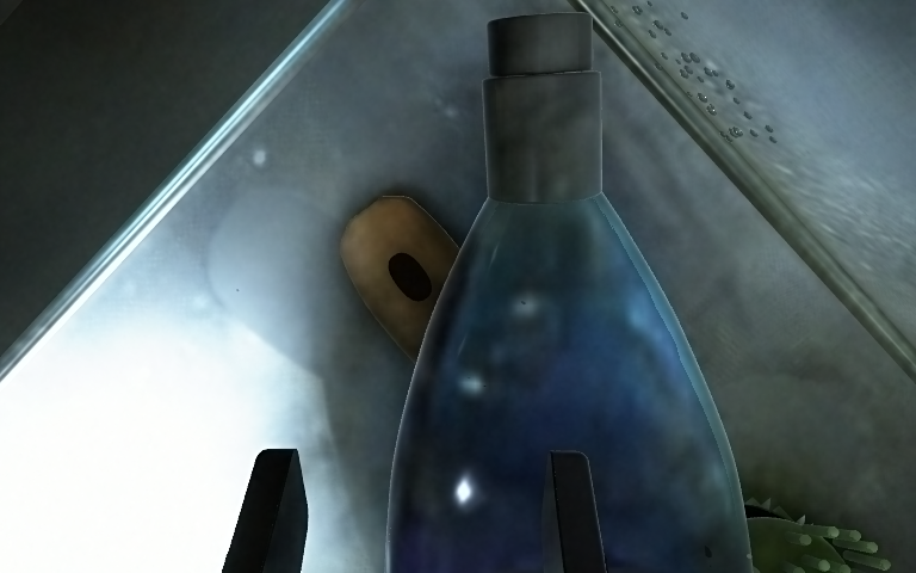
The left/right displacement of the point at 177,94 relative to the tool tip is 6.4 cm to the left.
The gap from the gripper tips to the point at 70,387 is around 17.0 cm.
Measured from the fingertips, the point at 722,306 is 15.5 cm away.
